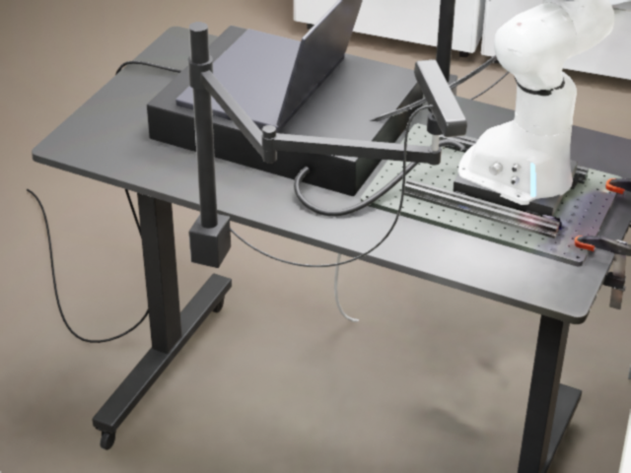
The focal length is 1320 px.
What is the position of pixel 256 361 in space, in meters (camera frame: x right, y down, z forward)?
(-0.157, 0.333, 3.530)

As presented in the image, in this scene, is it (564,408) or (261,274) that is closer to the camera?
(564,408)

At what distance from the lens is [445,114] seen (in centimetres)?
196.2

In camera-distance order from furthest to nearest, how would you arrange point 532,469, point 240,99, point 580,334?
point 580,334, point 532,469, point 240,99

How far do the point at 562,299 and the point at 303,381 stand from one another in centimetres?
118.6

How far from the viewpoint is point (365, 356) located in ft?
11.64

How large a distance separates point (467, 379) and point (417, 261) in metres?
1.05

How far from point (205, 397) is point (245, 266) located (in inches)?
21.17

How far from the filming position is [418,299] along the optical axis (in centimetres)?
373.1

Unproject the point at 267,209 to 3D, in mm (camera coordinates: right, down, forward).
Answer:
(-95, -54, 2628)

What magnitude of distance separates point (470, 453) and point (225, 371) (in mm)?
686

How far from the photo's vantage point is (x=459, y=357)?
3.55 metres

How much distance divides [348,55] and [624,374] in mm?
1214

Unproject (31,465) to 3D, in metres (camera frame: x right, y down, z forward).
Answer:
(-0.697, 0.562, 3.236)

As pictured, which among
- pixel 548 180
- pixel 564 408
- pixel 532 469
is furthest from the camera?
pixel 564 408

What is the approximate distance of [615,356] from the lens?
11.658ft

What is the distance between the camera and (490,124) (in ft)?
9.42

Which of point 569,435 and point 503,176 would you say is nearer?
point 503,176

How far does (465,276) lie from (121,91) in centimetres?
96.1

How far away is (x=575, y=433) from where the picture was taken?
10.934 feet

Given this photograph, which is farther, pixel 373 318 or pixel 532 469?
pixel 373 318

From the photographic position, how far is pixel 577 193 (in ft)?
8.71

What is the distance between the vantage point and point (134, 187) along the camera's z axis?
2.69 metres
